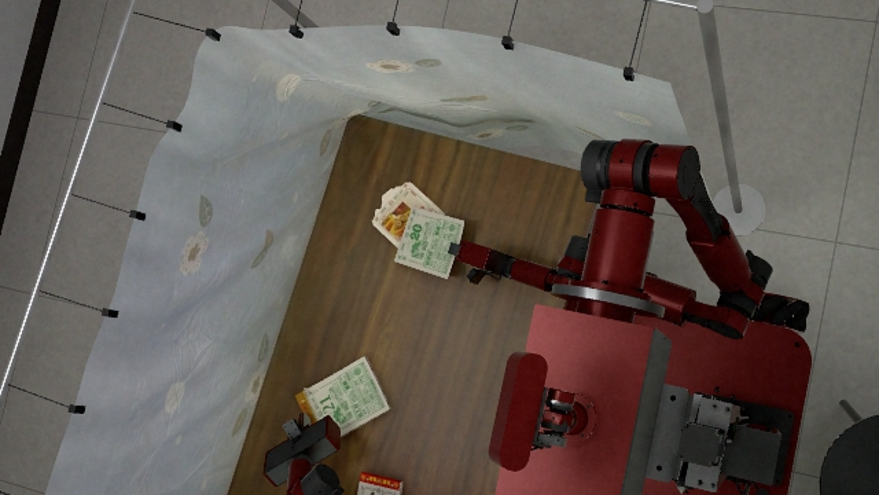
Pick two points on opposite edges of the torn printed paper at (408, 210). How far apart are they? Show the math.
Actual span: about 12.4 cm
Edges: (384, 235), (424, 195)
Span in the image = sqrt((424 - 384)^2 + (235 - 195)^2) = 57 px
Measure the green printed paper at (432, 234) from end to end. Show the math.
Actual span: about 12.6 cm
Edges: (420, 270), (439, 214)
Span in the image = sqrt((439 - 420)^2 + (270 - 214)^2) = 59 px
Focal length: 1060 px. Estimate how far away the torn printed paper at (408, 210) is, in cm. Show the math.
Depth = focal length * actual span / span in the image = 1060 * 12.4 / 57 = 230.6 cm
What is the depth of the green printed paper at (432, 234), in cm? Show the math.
Depth = focal length * actual span / span in the image = 1060 * 12.6 / 59 = 226.4 cm
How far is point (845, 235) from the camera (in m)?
2.737
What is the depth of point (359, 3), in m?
3.264
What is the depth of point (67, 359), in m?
3.382
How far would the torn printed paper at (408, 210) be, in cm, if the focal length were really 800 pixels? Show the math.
Depth = focal length * actual span / span in the image = 800 * 12.4 / 57 = 174.0 cm
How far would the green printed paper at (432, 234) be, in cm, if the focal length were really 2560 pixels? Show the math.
Depth = focal length * actual span / span in the image = 2560 * 12.6 / 59 = 546.7 cm
